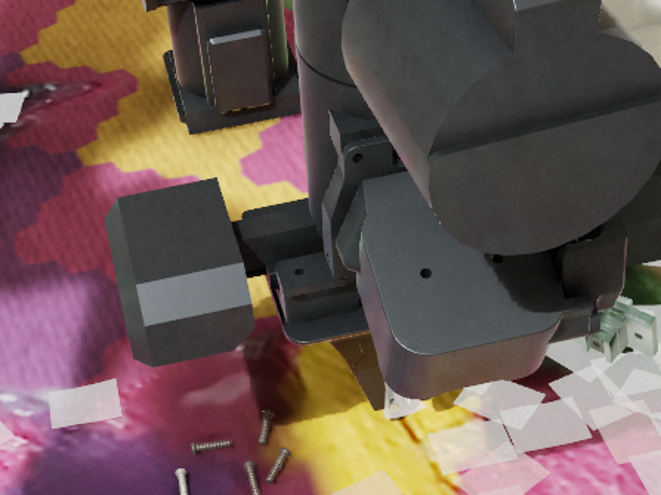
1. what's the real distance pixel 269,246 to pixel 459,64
14.9 centimetres.
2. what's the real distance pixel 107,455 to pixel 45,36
32.7 centimetres.
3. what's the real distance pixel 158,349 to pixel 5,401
14.8 centimetres.
